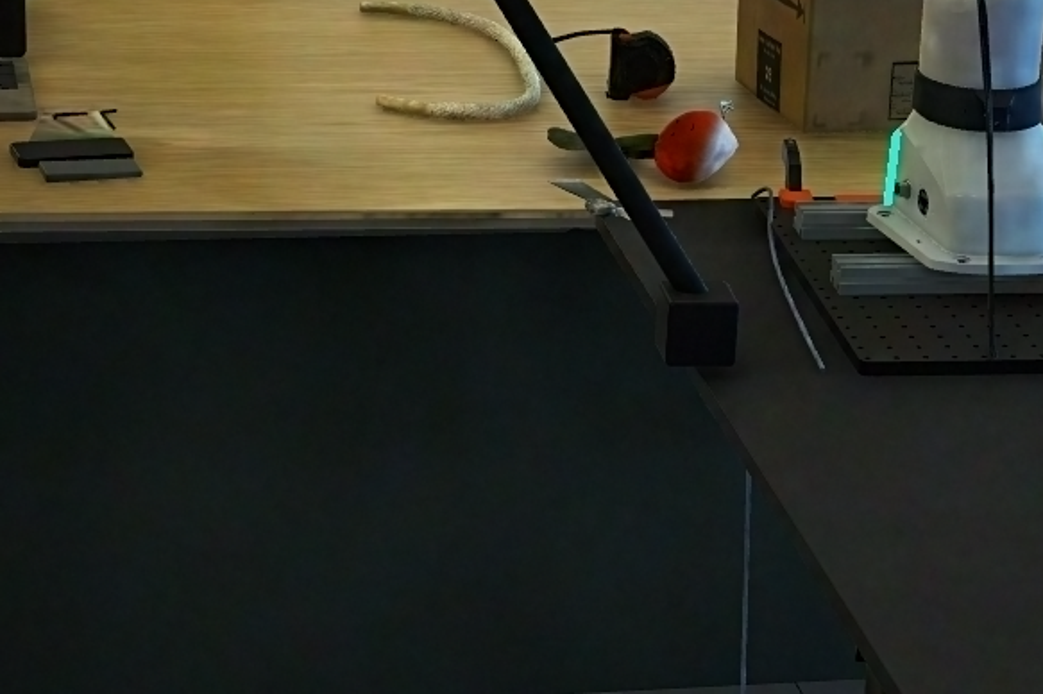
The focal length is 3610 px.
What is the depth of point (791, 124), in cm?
382.3
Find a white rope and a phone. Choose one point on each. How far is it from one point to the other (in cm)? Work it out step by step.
White rope: at (439, 110), depth ~ 377.5 cm
Phone: at (43, 149), depth ~ 356.8 cm
Offset across the image ~ 37.9 cm
Depth offset = 377.5 - 356.8 = 20.7 cm
Straight-line distance = sqrt(offset across the image**2 + depth offset**2) = sqrt(37.9**2 + 20.7**2) = 43.2 cm
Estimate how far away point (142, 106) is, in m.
3.764
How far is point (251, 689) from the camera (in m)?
4.783
